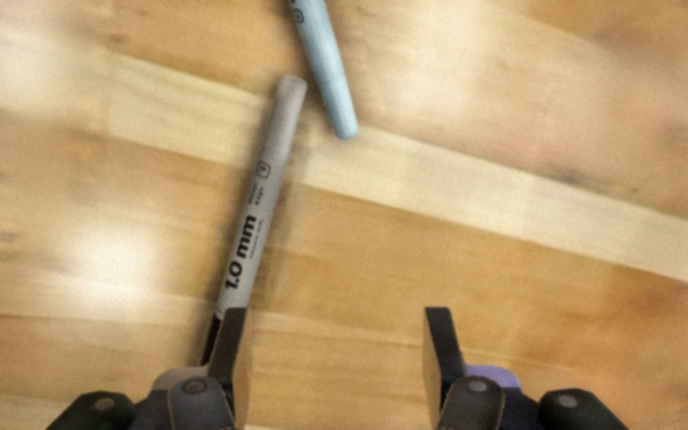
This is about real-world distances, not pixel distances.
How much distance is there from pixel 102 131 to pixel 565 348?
0.21 meters

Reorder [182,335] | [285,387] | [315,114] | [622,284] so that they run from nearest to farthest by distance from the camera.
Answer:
1. [315,114]
2. [182,335]
3. [285,387]
4. [622,284]

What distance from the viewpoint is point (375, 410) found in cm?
32.6

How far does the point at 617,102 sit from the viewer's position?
289 millimetres

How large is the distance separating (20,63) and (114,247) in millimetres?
67

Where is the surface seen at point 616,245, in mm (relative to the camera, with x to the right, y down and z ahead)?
(111, 12, 319)

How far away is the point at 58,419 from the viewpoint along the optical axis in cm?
16.0

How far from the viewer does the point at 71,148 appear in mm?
245

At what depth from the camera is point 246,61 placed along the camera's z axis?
247 millimetres

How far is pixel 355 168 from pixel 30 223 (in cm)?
10.9

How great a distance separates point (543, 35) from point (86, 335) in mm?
191

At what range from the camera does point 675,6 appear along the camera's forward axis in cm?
27.7

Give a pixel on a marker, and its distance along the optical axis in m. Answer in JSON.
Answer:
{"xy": [239, 278], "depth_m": 0.268}

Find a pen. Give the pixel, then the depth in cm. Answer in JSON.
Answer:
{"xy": [320, 39], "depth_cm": 23.9}

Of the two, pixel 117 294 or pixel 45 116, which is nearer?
pixel 45 116

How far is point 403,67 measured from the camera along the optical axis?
262 millimetres

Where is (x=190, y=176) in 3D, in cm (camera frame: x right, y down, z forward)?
(-5.1, -1.3, 25.9)

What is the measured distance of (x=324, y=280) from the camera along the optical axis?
291 millimetres

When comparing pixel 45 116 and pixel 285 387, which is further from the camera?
pixel 285 387
